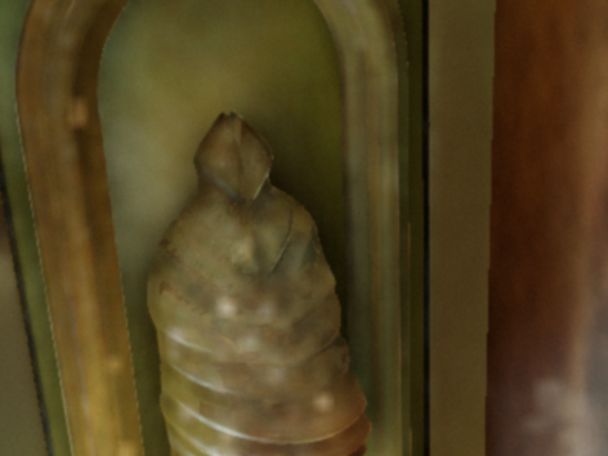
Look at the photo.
What's the as-the-crow-flies distance from the surface at (467, 195) to the surface at (594, 367)?
around 3.7cm

From this vantage point, how far off is the surface at (208, 287)?
around 15.2cm

Report the depth value at the surface at (426, 74).
around 17.0cm

